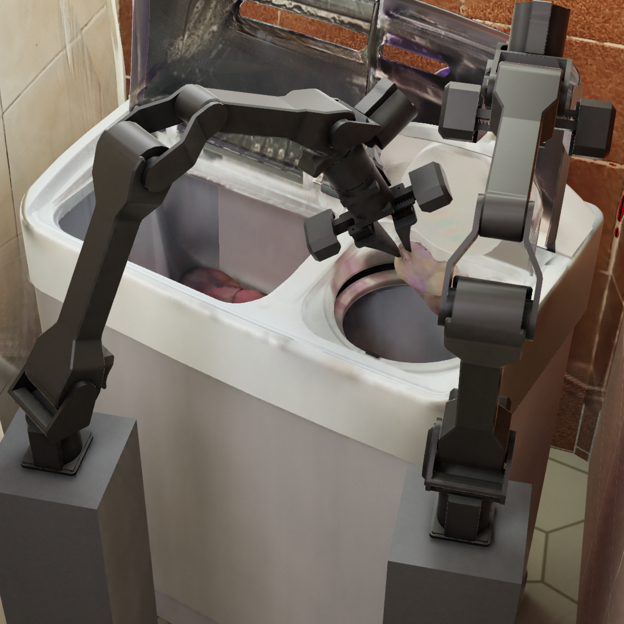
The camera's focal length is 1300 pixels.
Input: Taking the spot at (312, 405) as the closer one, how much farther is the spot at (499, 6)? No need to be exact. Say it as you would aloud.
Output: thirty-five centimetres
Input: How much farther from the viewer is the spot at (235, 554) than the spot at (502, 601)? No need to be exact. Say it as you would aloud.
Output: sixty-two centimetres
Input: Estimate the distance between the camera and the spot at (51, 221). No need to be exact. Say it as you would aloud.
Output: one hundred seventy-nine centimetres
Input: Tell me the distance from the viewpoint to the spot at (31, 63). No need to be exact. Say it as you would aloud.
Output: one hundred ninety-five centimetres
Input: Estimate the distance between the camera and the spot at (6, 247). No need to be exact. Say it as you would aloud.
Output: one hundred ninety-nine centimetres
